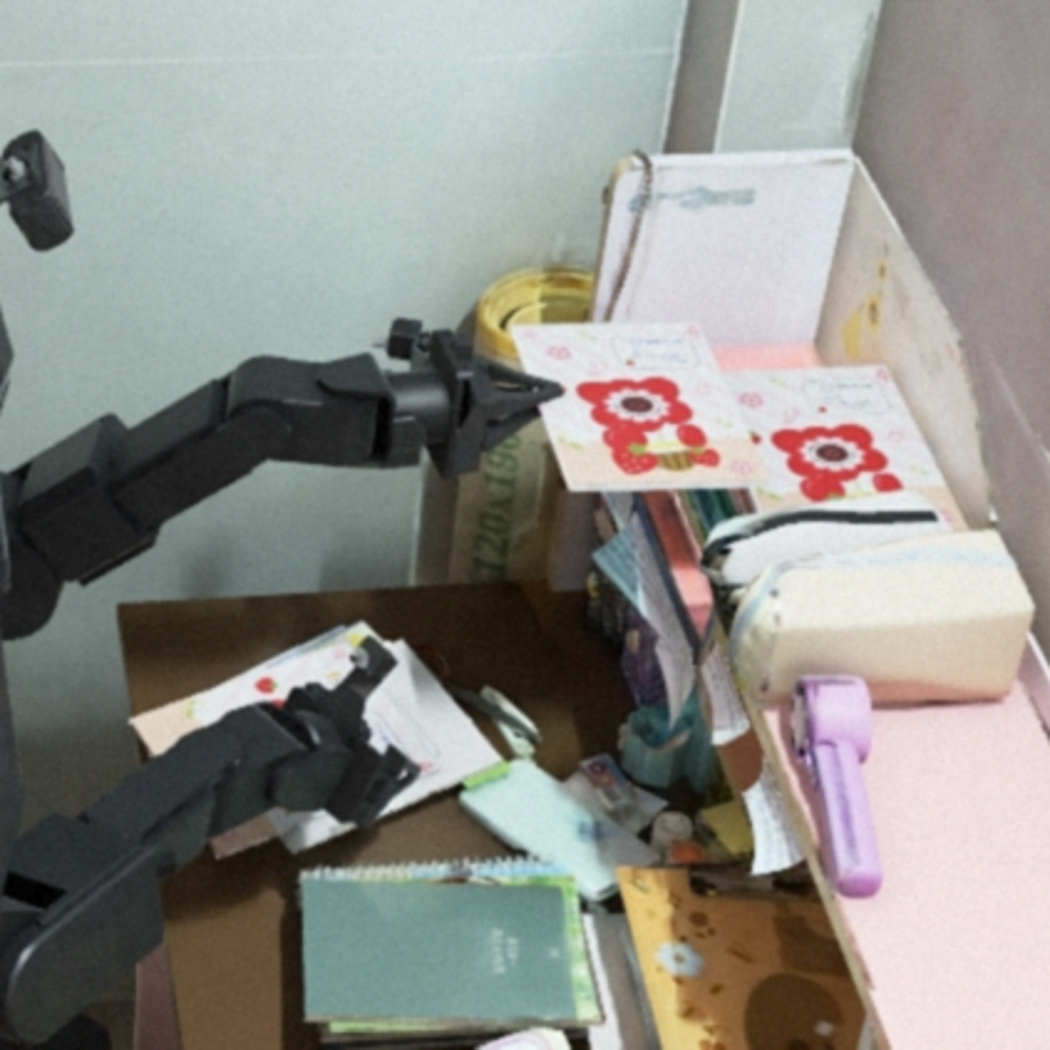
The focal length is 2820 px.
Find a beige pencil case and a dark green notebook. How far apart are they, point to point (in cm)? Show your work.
Beige pencil case: pixel (817, 619), depth ≈ 197.8 cm
Dark green notebook: pixel (381, 956), depth ≈ 219.2 cm
Gap across the image ≈ 40.6 cm
Depth gap = 219.2 - 197.8 = 21.4 cm
Straight-line distance = sqrt(gap across the image^2 + depth gap^2) = sqrt(40.6^2 + 21.4^2) = 45.9 cm
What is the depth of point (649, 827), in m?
2.400
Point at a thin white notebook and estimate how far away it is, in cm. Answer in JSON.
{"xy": [418, 688], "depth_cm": 245.7}
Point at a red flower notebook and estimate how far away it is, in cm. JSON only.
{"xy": [654, 398], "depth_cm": 220.4}
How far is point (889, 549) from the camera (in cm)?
200.5
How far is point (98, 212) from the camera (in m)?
2.494
